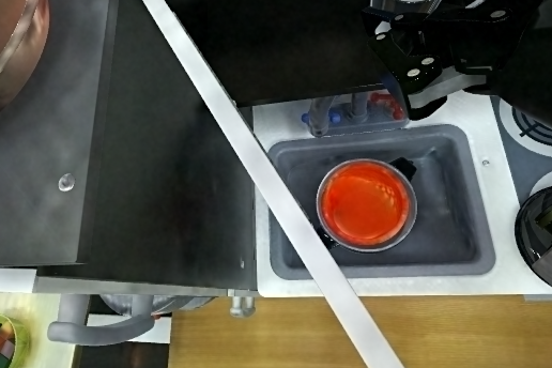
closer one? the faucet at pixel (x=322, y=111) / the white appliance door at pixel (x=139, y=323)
white appliance door
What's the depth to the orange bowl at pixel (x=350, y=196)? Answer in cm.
54.4
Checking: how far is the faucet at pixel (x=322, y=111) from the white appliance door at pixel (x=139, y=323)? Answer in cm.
24.2
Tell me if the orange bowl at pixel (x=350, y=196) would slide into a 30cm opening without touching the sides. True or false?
true
